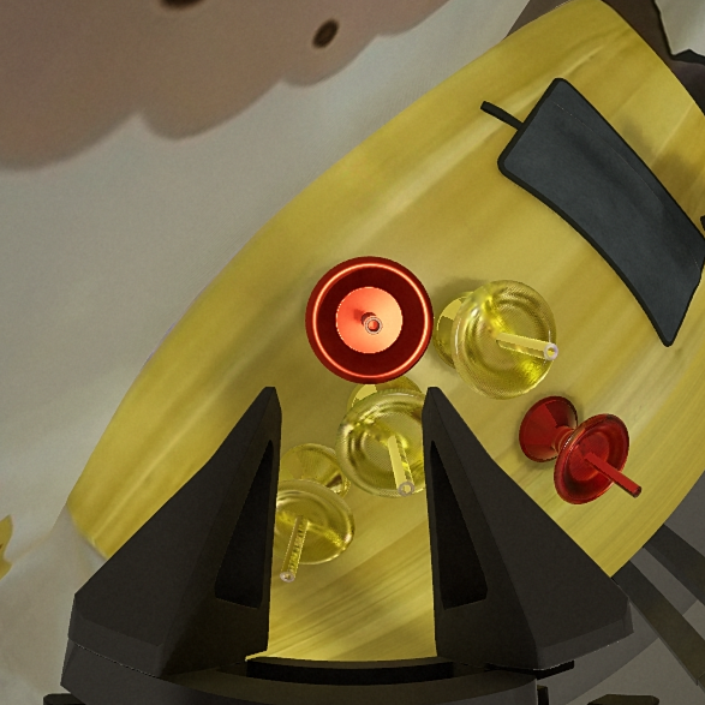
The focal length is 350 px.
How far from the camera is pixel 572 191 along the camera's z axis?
0.810 feet

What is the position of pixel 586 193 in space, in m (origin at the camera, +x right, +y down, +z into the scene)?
(0.214, -0.145, 0.246)

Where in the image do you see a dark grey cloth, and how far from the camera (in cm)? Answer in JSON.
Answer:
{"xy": [574, 136], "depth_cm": 23.3}

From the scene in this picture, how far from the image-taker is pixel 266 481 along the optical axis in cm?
9.0

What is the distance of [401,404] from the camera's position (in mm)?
203

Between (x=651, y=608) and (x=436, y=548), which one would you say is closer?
(x=436, y=548)

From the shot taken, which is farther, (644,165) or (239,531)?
(644,165)

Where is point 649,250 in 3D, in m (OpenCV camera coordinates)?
(0.296, -0.102, 0.250)

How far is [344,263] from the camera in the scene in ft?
0.629

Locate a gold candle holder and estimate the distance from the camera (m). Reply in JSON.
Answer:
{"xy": [468, 328], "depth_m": 0.199}

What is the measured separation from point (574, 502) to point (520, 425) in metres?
0.087

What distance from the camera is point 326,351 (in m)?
0.198

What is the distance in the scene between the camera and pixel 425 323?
0.639 feet

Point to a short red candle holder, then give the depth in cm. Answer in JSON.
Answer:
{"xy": [545, 431], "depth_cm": 26.1}

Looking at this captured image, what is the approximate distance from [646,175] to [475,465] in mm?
391

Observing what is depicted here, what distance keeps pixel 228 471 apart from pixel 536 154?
32.5cm

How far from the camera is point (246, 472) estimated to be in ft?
0.232

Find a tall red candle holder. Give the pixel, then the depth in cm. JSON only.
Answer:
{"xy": [390, 316], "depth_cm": 20.2}

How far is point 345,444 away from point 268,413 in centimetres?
12.4

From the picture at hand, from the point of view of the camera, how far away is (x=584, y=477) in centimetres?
21.4
